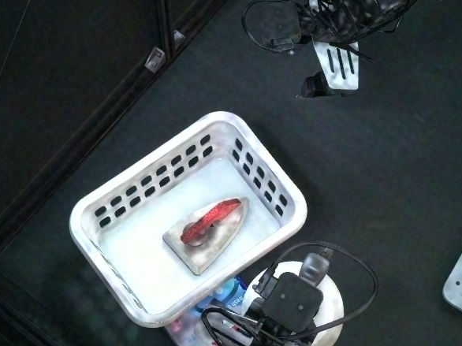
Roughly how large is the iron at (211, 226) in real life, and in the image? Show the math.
Real size ≈ 12.5 cm
Opposite edges: (178, 257), (245, 196)
Size in pixels = sqrt((245 - 178)^2 + (257 - 196)^2) = 91 px
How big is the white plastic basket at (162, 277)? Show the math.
Real size ≈ 27.6 cm
Opposite edges: (100, 278), (271, 156)
Size in pixels = sqrt((271 - 100)^2 + (278 - 156)^2) = 210 px
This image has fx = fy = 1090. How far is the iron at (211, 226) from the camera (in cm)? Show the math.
Distance = focal length * real size / size in pixels = 1090 * 12.5 / 91 = 149.7 cm
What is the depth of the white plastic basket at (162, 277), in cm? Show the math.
Distance = focal length * real size / size in pixels = 1090 * 27.6 / 210 = 143.3 cm
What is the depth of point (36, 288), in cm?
149.9
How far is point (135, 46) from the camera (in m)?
1.520
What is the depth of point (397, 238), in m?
1.533
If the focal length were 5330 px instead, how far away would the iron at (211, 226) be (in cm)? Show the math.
Distance = focal length * real size / size in pixels = 5330 * 12.5 / 91 = 732.1 cm
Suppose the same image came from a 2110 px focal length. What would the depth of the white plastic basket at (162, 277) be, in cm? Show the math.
Distance = focal length * real size / size in pixels = 2110 * 27.6 / 210 = 277.3 cm
